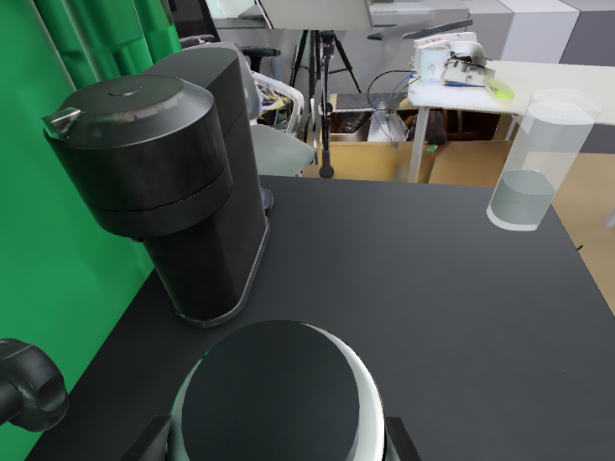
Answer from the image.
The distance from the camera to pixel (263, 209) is 593 millimetres.
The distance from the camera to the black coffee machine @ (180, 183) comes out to 305 millimetres.
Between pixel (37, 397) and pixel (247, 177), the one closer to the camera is pixel (37, 397).
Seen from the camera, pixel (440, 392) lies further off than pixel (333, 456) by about 293 millimetres.
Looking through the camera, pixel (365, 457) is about 118 millimetres away.
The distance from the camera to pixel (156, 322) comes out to 489 millimetres.
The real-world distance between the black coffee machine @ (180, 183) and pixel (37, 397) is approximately 186 millimetres.
